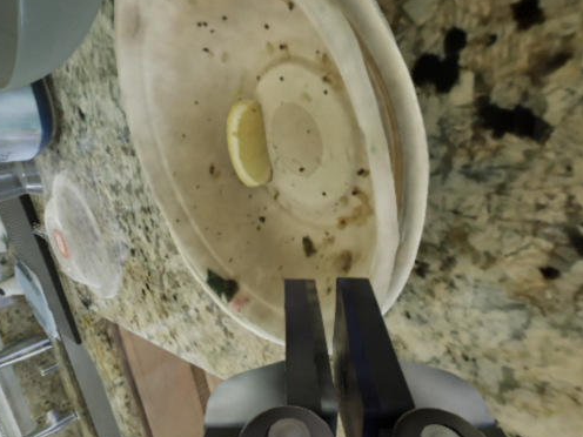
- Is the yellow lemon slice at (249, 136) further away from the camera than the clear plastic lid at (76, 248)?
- No
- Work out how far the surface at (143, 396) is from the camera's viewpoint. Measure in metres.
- Around 0.847 metres
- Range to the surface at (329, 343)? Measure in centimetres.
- Around 17.0 centimetres
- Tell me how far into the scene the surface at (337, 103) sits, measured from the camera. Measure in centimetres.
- Around 18.7 centimetres
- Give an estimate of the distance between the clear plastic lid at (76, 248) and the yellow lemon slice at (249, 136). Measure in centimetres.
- Around 42.9 centimetres
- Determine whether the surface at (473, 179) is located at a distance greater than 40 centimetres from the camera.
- No
